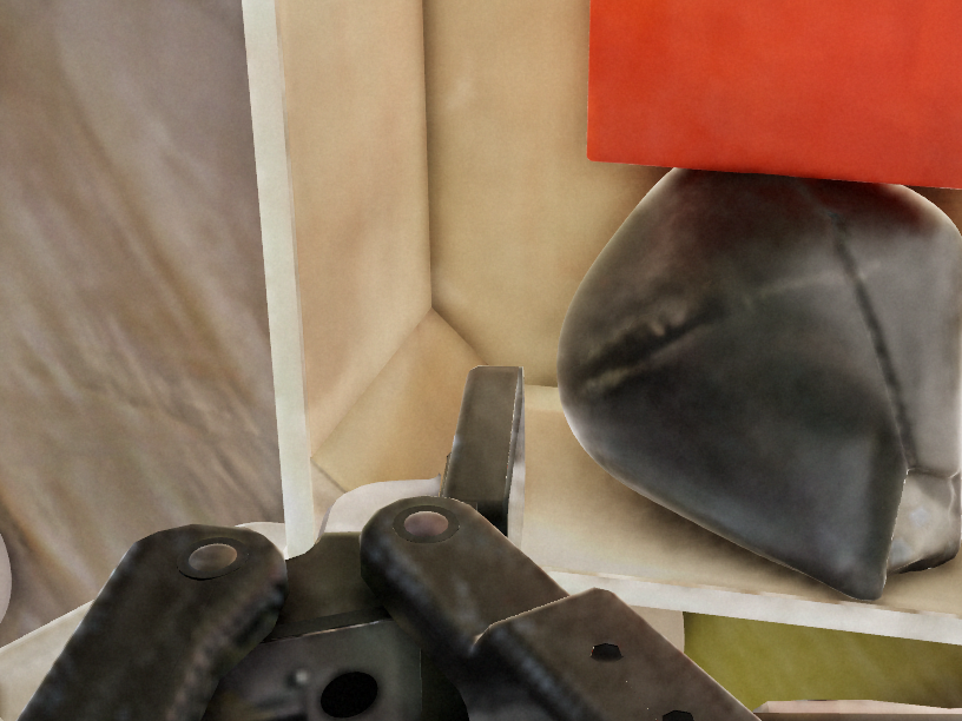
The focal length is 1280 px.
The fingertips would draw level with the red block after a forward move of 0.7 inches.
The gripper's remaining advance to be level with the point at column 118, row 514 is 3.0 inches.
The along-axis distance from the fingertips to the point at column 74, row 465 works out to 3.1 inches.
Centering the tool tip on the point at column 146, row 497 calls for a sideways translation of 4.7 inches left.
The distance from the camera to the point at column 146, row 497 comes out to 10.3 inches.
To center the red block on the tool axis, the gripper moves 0.5 inches right and 1.8 inches up.
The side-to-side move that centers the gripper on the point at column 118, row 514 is 4.9 inches left.
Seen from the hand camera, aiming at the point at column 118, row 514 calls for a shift down.
